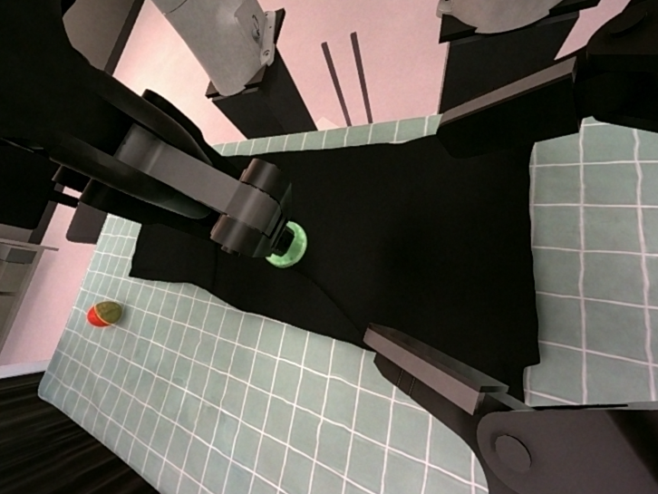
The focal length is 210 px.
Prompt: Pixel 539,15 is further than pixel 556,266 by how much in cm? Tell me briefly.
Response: The depth of pixel 539,15 exceeds that of pixel 556,266 by 7.0 centimeters.

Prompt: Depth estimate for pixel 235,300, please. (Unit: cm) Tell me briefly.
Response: The range from the camera to pixel 235,300 is 31.5 centimeters.

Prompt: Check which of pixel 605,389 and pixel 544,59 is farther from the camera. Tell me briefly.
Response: Between pixel 605,389 and pixel 544,59, the one lying at greater depth is pixel 544,59.

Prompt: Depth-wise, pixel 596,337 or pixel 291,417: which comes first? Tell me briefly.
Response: Between pixel 596,337 and pixel 291,417, the one that comes first in depth is pixel 596,337.

